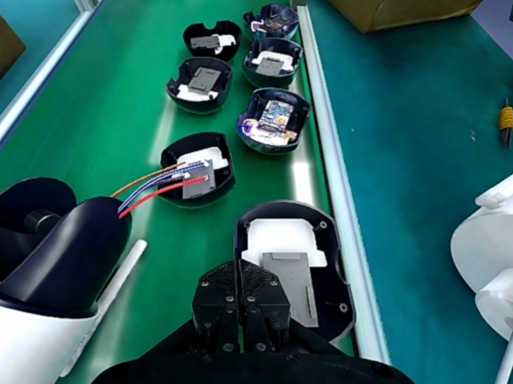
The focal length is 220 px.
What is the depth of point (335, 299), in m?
0.187
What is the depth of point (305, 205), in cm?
20.0
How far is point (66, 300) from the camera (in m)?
0.160
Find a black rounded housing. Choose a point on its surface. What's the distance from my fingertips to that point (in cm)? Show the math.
Where the fingertips would meet: at (237, 275), depth ≈ 18.6 cm
Black rounded housing: at (213, 74), depth ≈ 37.9 cm
Forward = object depth - fingertip depth = 37.9 - 18.6 = 19.3 cm
Right of the fingertips ≈ -3.6 cm
Down from the fingertips ≈ -25.5 cm
Total distance = √(forward² + right² + down²) = √(19.3² + (-3.6)² + (-25.5)²) = 32.2 cm
